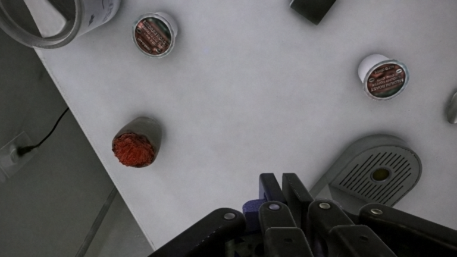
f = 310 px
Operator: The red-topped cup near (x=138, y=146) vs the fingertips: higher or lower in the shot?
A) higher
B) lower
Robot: A)
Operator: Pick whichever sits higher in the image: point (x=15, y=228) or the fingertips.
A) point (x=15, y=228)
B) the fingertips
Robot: B)
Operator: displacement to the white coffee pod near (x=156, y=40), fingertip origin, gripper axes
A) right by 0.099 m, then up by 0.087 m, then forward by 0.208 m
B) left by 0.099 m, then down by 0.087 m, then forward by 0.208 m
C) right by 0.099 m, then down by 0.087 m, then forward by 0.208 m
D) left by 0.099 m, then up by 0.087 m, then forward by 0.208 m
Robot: D)
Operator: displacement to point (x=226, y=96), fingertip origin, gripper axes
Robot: left by 0.018 m, then up by 0.016 m, then forward by 0.268 m
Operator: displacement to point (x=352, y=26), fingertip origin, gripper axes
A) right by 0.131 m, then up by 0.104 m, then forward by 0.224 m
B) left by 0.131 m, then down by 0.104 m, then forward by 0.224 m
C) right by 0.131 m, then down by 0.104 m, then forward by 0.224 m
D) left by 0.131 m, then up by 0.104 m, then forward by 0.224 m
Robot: A)
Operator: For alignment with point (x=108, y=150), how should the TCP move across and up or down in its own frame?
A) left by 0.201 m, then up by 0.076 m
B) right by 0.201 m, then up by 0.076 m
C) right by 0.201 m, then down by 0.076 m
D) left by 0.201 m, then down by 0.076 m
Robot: D)
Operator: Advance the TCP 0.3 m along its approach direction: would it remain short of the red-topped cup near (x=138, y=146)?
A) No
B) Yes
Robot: A)
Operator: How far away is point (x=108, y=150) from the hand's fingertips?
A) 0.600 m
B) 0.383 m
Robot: B)
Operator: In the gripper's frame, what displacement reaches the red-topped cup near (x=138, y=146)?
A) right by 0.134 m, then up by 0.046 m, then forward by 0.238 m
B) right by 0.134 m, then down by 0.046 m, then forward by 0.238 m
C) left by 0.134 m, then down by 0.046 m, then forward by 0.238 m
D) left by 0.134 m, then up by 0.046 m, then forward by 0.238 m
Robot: C)
